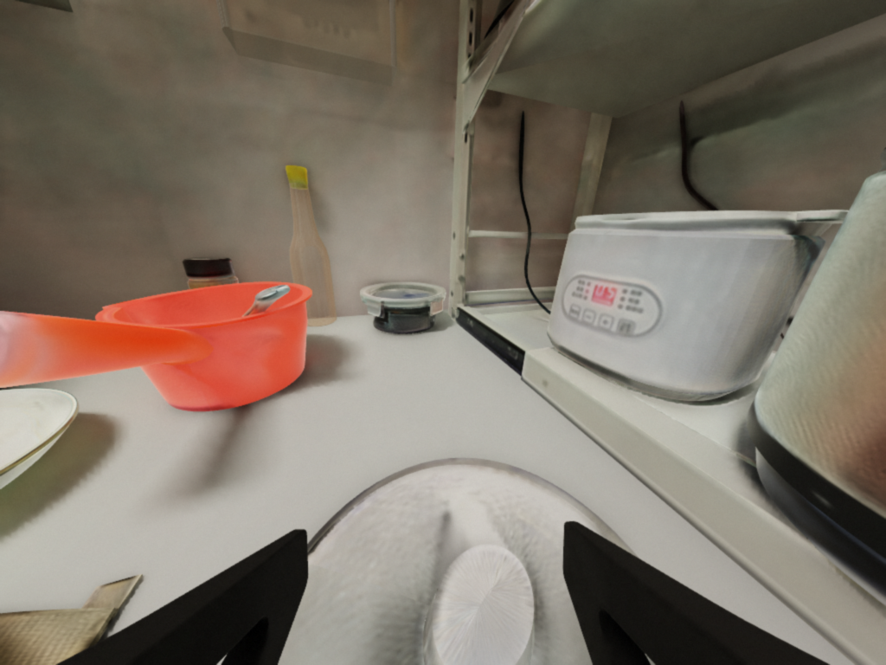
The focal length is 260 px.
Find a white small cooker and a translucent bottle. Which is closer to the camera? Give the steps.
White small cooker: at (667, 308), depth ≈ 20.0 cm
Translucent bottle: at (317, 259), depth ≈ 42.4 cm
Comparison: 20.0 < 42.4
Closer: white small cooker
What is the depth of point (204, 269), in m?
0.36
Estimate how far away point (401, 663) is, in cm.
8.3
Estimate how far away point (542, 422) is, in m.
0.25
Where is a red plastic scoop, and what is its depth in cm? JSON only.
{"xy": [185, 329], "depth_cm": 20.9}
